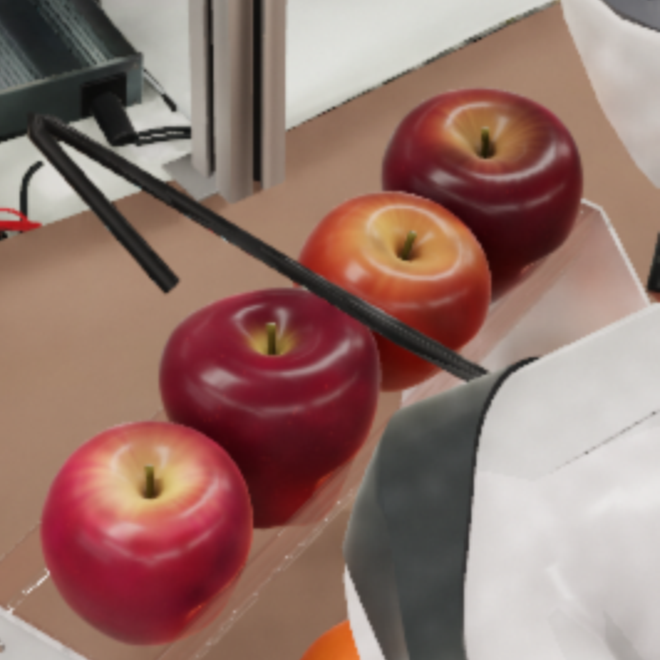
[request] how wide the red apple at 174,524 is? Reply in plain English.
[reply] The width of the red apple at 174,524 is 81 millimeters.
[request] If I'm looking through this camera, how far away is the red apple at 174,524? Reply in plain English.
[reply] From the look of it, the red apple at 174,524 is 839 millimeters from the camera.
